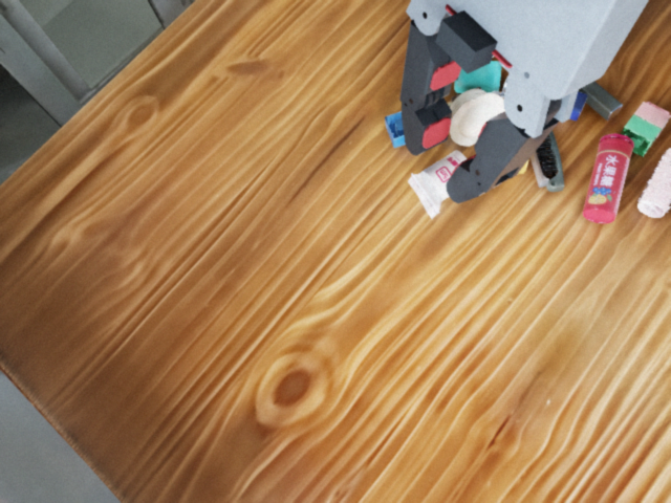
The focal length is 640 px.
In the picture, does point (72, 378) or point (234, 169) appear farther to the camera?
point (234, 169)

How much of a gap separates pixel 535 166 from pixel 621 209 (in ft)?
0.323

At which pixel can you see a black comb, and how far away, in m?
[537,163], 0.686 m

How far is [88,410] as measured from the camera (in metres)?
0.670

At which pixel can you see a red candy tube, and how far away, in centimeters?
[603, 190], 64.9 centimeters

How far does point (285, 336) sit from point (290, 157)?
21.4cm

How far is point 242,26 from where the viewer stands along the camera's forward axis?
32.75 inches

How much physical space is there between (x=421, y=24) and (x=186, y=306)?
37.7 centimetres

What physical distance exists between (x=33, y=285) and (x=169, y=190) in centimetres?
18.7

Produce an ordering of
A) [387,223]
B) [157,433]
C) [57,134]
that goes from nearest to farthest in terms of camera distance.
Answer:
[157,433] < [387,223] < [57,134]

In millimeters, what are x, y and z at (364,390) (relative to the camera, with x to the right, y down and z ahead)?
(29, 138, 640)

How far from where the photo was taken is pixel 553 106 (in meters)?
0.498

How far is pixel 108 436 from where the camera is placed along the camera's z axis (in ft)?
2.155

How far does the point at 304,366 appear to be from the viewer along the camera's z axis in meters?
0.657

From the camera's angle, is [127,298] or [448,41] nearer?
[448,41]

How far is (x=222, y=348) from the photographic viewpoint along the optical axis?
2.216 feet

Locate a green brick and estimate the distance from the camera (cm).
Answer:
(636, 127), 67.0 cm

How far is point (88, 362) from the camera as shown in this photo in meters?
0.690

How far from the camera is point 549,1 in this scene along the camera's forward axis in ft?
1.409

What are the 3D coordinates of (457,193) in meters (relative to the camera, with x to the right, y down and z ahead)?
(0.120, -0.057, 0.634)
